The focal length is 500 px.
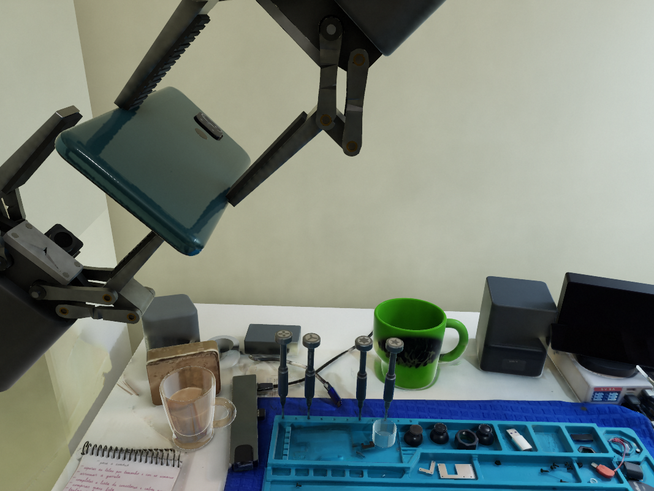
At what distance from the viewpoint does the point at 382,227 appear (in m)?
0.81

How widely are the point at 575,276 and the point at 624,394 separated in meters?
0.16

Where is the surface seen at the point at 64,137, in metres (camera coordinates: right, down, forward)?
(-0.108, -0.044, 0.210)

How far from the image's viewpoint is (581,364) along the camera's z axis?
0.66 meters

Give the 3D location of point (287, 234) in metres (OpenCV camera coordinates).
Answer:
(-0.064, -0.018, 0.812)

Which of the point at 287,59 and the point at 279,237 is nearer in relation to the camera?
the point at 287,59

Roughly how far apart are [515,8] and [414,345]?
1.566 feet

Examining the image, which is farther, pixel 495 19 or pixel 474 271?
pixel 474 271

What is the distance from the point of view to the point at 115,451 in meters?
0.56

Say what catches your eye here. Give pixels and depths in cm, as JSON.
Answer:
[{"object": "phone back cover", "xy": [187, 209], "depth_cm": 24.1}, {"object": "clear small cup", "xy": [384, 435], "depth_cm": 58.8}, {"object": "grey usb hub", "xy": [241, 447], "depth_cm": 55.6}, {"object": "spiral notepad", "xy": [96, 477], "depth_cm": 53.0}, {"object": "glass mug", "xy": [182, 408], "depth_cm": 53.8}, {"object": "dark grey speaker", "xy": [515, 335], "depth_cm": 67.6}]

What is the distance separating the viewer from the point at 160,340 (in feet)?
2.15

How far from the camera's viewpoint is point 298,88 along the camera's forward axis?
0.72 meters

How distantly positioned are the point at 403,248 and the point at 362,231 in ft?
0.25

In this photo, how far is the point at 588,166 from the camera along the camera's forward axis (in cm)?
78.6

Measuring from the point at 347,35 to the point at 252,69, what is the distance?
0.49 meters

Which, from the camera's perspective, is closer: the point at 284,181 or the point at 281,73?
the point at 281,73

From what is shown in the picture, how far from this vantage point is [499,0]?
68.0cm

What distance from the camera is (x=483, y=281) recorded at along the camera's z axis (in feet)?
2.84
